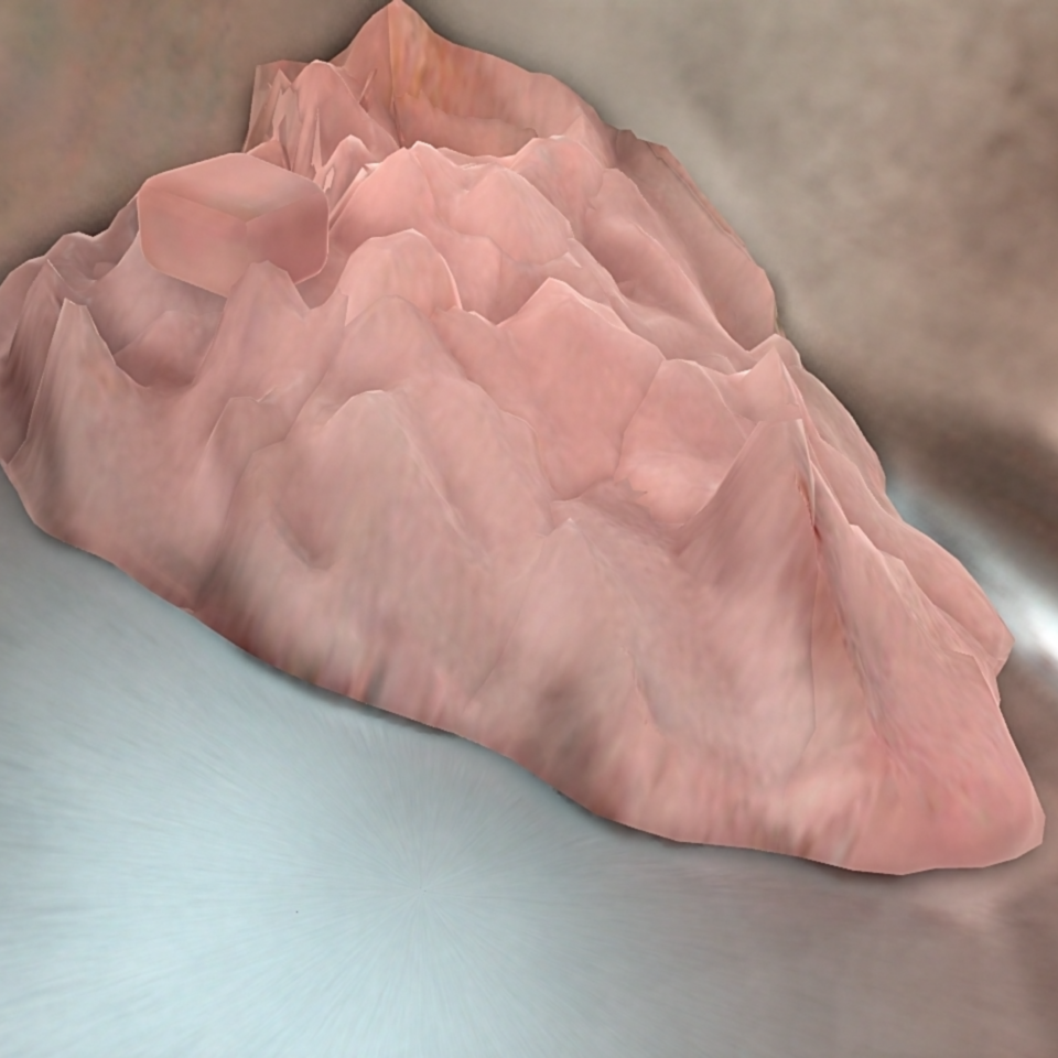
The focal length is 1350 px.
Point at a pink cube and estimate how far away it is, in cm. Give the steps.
Position in the image: (182, 234)
Edges: (140, 242), (328, 206)
Span in the image = sqrt((328 - 140)**2 + (242 - 206)**2) = 191 px
True span ~ 1.9 cm
Distance from the camera = focal length * true span / span in the image = 1350 * 1.9 / 191 = 13.4 cm
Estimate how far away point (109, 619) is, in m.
0.13
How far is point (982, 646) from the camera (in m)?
0.15
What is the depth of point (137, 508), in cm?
13.3
